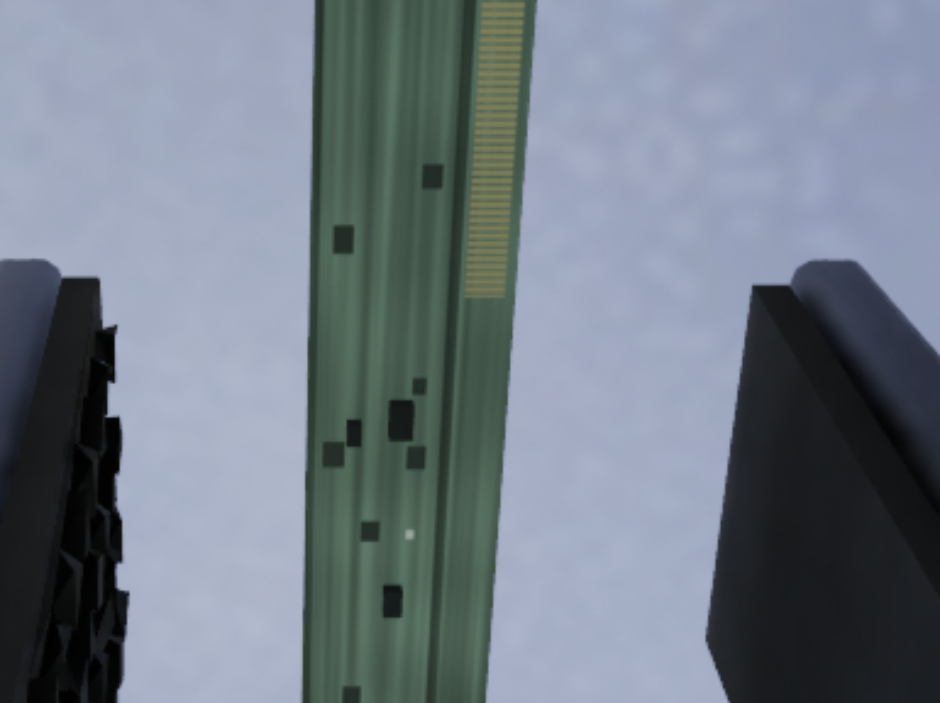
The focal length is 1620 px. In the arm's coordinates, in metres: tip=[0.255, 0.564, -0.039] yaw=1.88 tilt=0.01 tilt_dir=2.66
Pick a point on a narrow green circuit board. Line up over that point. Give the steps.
Narrow green circuit board: pixel (423, 467)
Going straight down, the gripper lands at: (411, 416)
Gap right in the picture ≈ 0.001 m
Gap up in the picture ≈ -0.004 m
Picture right, in the arm's axes = (cos(yaw), sin(yaw)) = (cos(1.88), sin(1.88)) = (-0.304, 0.953)
Picture up, in the arm's axes = (-sin(yaw), cos(yaw)) = (-0.953, -0.304)
Move = gap right · picture right + gap up · picture up = 0.001 · (-0.304, 0.953) + (-0.004) · (-0.953, -0.304) = (0.004, 0.002) m
New position = tip + move = (0.255, 0.564) + (0.004, 0.002) = (0.259, 0.566) m
Distance to move = √(0.004² + 0.002²) = 0.004 m
Lined up before moving (within 0.02 m)? 0.004 < 0.02, so yes
